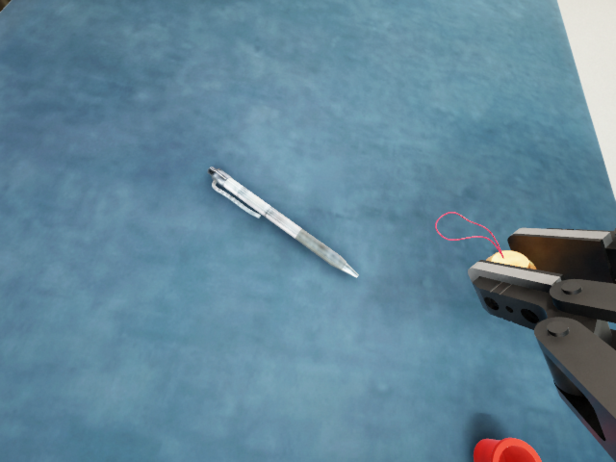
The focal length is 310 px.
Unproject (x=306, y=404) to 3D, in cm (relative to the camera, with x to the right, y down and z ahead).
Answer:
(-0.1, 11.0, 19.7)

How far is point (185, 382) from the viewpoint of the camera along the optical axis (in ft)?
0.633

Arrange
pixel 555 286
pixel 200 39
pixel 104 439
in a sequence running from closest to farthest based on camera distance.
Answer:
1. pixel 555 286
2. pixel 104 439
3. pixel 200 39

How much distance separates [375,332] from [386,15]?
356 millimetres

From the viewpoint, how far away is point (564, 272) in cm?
13.4

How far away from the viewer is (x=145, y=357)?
195 millimetres

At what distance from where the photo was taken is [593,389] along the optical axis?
0.072 m

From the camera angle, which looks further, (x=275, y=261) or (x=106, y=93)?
(x=106, y=93)

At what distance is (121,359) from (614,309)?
234 millimetres

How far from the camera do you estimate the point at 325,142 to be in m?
0.280

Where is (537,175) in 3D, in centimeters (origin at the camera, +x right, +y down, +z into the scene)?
(22.0, -5.3, 29.8)

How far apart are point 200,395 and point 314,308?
0.292 ft

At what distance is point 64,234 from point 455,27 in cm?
45.3

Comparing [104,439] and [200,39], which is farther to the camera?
[200,39]

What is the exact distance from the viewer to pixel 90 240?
0.219 meters

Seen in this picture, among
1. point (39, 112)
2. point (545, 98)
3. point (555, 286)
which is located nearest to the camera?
point (555, 286)

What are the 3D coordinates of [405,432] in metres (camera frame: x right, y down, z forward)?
(0.062, 0.128, 0.198)

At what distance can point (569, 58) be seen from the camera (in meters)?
0.380

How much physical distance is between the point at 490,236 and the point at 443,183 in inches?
2.35

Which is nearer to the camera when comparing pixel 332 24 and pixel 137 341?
pixel 137 341

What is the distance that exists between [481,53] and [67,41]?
429 millimetres

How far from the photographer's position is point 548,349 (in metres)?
0.086

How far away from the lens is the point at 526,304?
4.43 inches
